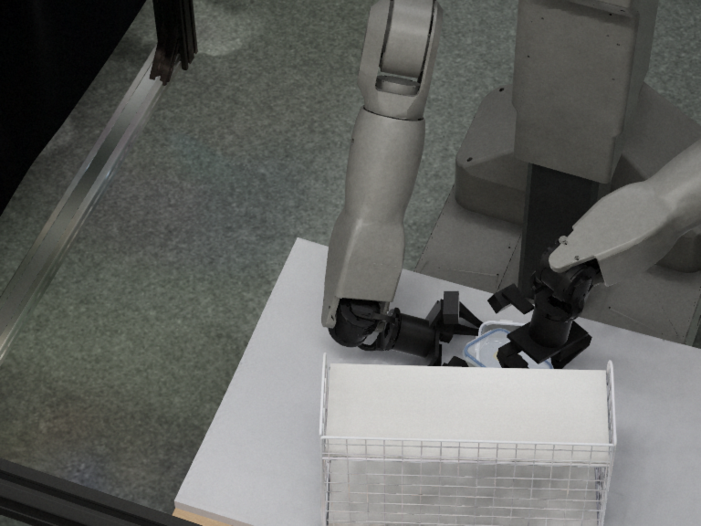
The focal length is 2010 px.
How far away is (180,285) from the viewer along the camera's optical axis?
3.942 metres

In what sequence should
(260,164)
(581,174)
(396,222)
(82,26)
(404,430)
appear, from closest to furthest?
1. (404,430)
2. (396,222)
3. (581,174)
4. (82,26)
5. (260,164)

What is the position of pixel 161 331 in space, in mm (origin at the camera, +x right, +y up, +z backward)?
(-365, -131, -3876)

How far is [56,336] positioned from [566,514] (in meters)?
1.353

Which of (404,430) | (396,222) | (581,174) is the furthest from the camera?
(581,174)

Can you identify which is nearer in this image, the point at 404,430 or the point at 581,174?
the point at 404,430

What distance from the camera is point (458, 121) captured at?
418.9cm

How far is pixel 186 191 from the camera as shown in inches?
160.90

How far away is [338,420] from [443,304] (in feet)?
0.954

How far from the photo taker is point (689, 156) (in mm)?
2774

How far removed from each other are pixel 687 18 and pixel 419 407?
6.139ft

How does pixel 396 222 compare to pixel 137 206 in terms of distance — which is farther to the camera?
pixel 137 206

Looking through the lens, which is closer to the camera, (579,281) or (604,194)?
(579,281)

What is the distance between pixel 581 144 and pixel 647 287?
1.617ft

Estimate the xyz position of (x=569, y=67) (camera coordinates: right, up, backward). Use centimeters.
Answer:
(33.4, 29.9, -307.0)

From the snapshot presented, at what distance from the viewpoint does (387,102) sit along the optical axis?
2859 millimetres

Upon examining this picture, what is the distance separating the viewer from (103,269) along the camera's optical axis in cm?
396.9

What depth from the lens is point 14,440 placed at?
3.730 metres

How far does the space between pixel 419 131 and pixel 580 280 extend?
32.6cm

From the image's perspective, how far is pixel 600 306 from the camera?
357.9cm

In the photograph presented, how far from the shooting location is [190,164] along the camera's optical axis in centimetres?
413.0

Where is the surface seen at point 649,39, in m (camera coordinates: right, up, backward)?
(0.465, 0.347, -3.129)

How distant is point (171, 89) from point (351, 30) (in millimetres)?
418
